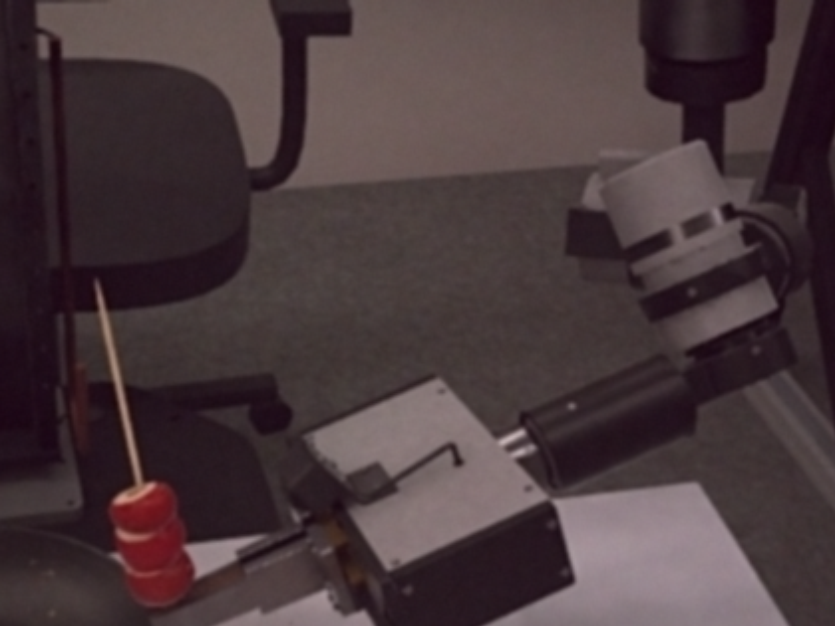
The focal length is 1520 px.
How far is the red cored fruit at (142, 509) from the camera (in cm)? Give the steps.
Real size ≈ 2.9 cm
Opposite edges: (112, 520), (176, 499)
Apparent size = √((176 − 112)² + (520 − 499)²) = 67 px
Distance from the camera = focal length × real size / apparent size = 1520 × 2.9 / 67 = 65.8 cm
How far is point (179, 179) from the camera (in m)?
1.613
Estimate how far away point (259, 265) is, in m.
2.364
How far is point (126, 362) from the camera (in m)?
2.143
